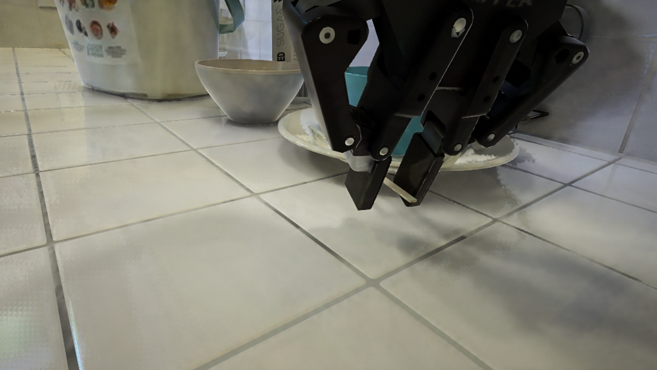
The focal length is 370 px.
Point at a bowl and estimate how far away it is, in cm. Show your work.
Position in the image: (279, 81)
Endpoints: (207, 91), (298, 91)
Size in the image = 298 - 207 = 91 px
True size ~ 9.9 cm
Depth = focal length * true size / size in the image = 370 * 9.9 / 91 = 40.3 cm
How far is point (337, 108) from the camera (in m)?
0.139
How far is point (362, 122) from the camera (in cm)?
15.6
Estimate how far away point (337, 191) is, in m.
0.258
